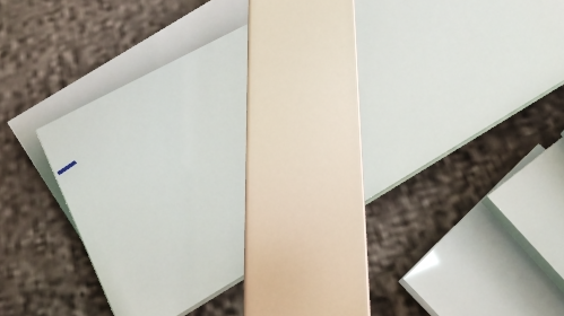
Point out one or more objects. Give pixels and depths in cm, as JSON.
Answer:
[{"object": "yellow spirit level", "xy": [285, 161], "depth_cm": 8.1}]

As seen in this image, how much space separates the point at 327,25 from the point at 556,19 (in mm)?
111

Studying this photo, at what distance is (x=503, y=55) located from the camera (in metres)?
0.164

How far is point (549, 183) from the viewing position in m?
0.155

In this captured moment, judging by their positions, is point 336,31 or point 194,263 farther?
point 194,263

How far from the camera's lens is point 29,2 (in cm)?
18.9

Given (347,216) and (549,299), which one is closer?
(347,216)

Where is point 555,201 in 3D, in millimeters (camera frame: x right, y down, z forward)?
(72, 11, 153)

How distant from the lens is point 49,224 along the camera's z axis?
16.1 centimetres

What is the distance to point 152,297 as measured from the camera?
13.8 cm

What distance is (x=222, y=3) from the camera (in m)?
0.180

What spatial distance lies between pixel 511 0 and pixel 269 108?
11.9cm

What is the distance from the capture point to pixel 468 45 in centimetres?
16.5

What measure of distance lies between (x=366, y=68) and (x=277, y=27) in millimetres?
79

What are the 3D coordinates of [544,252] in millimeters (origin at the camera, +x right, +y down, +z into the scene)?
(66, 24, 147)

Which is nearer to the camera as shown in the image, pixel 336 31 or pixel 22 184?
pixel 336 31

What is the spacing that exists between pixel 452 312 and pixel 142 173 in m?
0.086

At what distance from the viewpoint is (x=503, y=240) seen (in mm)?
153
